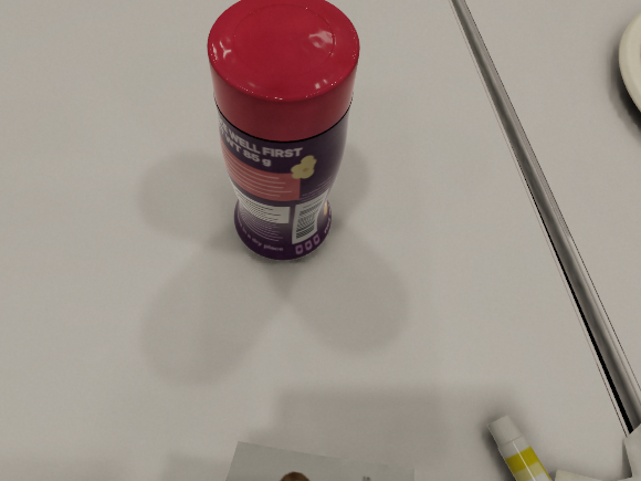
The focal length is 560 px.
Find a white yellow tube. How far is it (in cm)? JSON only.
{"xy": [514, 450], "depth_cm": 22.2}
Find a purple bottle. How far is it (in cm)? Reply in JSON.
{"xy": [270, 226], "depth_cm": 24.6}
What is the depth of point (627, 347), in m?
0.26
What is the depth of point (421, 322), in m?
0.26
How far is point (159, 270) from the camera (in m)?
0.27
